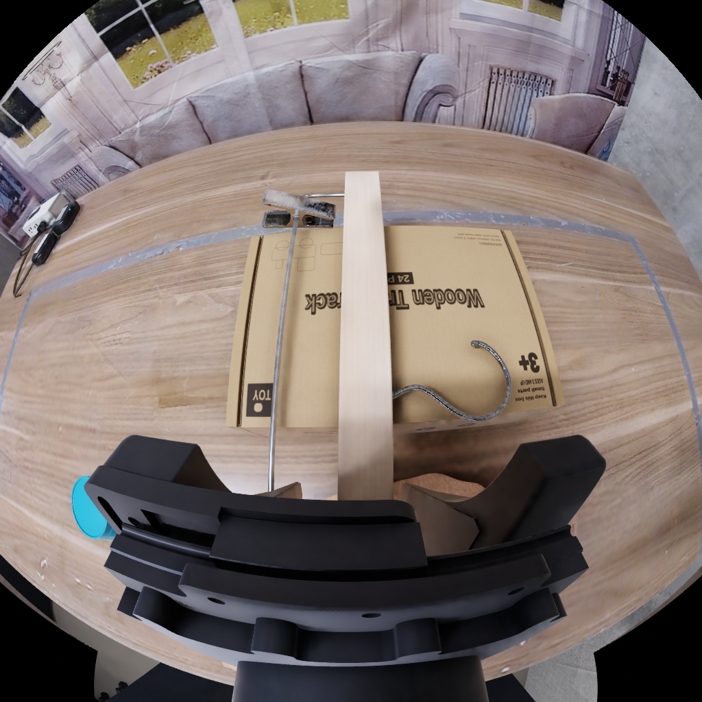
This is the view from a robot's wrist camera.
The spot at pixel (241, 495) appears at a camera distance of 3.9 centimetres.
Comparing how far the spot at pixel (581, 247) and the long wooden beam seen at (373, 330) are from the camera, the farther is the spot at pixel (581, 247).
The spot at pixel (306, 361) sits 17.2 centimetres from the camera.
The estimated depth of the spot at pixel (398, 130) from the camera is 37.8 centimetres.
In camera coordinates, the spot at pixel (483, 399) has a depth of 15.9 centimetres.
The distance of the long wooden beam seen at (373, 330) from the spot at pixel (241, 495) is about 13.0 centimetres.
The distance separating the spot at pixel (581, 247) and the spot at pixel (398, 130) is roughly 32.1 centimetres.
